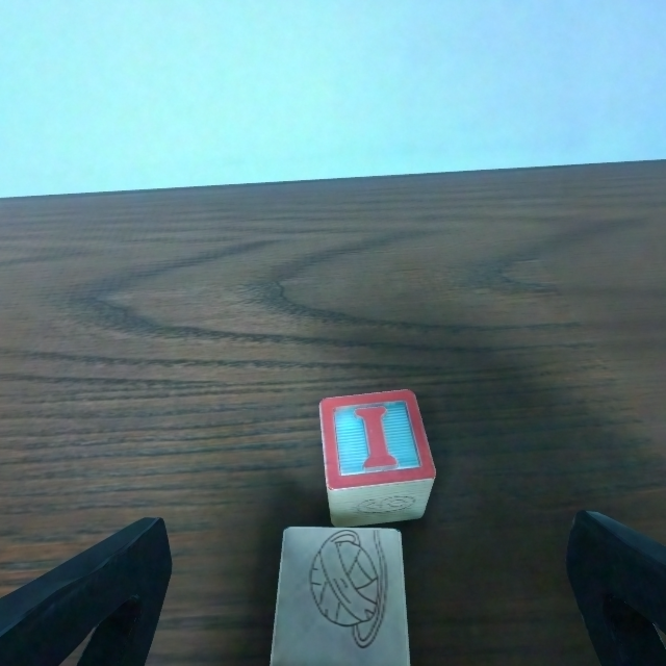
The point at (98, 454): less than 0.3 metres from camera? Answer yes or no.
yes
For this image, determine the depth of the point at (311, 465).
15.2 centimetres
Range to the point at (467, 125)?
32.9 centimetres
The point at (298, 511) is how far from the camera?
14.2 centimetres
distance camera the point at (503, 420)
16.1 centimetres
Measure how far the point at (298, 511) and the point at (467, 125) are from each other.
30.7 centimetres
